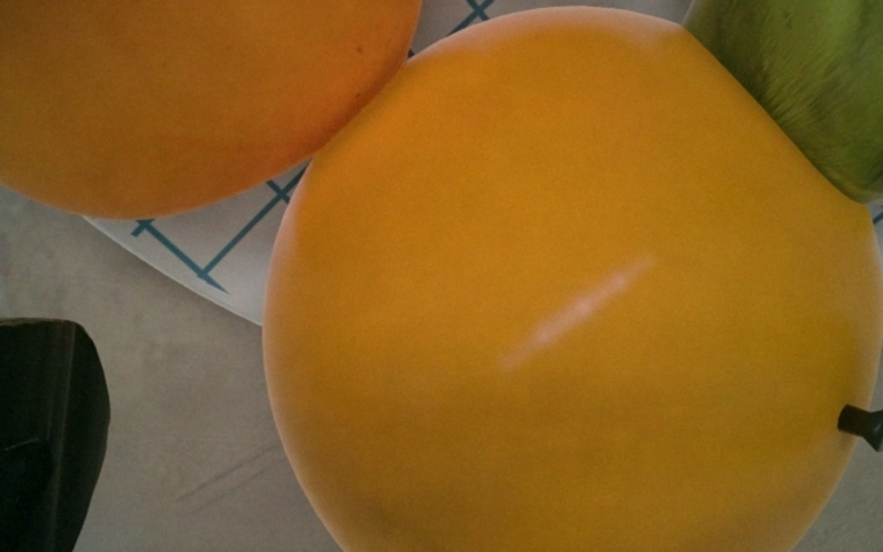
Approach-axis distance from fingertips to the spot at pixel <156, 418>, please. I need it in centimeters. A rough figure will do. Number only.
7

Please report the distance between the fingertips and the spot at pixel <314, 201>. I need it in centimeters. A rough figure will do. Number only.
3

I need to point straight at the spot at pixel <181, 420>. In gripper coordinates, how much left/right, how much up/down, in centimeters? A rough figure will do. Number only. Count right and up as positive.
-6, -4

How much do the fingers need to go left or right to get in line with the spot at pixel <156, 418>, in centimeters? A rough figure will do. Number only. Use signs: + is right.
-7

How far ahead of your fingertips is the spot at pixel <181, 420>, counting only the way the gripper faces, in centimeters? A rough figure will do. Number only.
7

